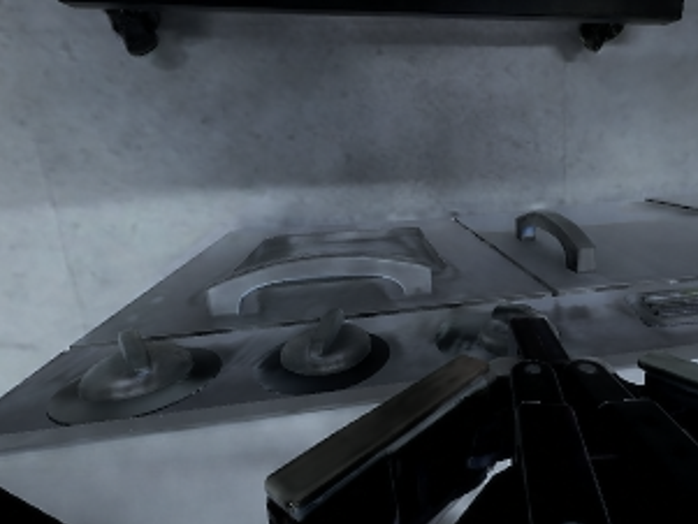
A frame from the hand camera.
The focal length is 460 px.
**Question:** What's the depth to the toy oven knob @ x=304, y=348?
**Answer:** Approx. 200 mm.

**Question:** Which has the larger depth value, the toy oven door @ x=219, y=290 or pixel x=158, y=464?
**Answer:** The toy oven door @ x=219, y=290.

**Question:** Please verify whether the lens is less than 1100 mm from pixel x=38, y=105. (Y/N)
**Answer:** Y.

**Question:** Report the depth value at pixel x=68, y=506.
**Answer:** Approx. 169 mm.

